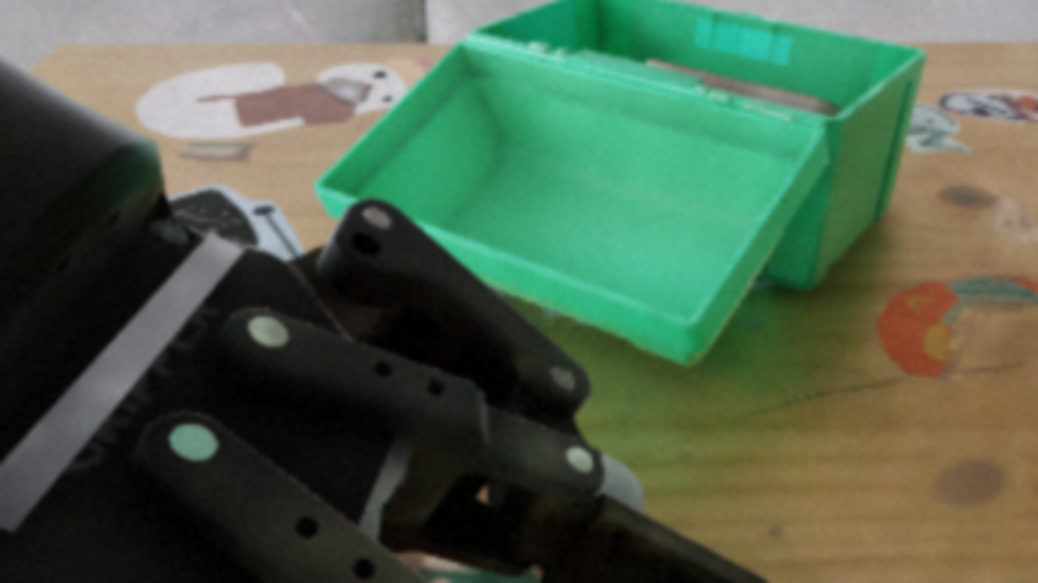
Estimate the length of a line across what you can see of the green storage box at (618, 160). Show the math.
Real size ~ 16.4 cm
Endpoints: (393, 104), (871, 224)
Size in the image = sqrt((871 - 393)**2 + (224 - 104)**2) = 493 px
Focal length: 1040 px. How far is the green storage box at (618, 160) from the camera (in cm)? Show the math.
Depth = focal length * real size / size in the image = 1040 * 16.4 / 493 = 34.6 cm
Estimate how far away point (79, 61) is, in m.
0.506
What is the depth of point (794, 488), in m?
0.250
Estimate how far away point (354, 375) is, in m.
0.159
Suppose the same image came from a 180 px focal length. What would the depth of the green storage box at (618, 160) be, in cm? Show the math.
Depth = focal length * real size / size in the image = 180 * 16.4 / 493 = 6.0 cm
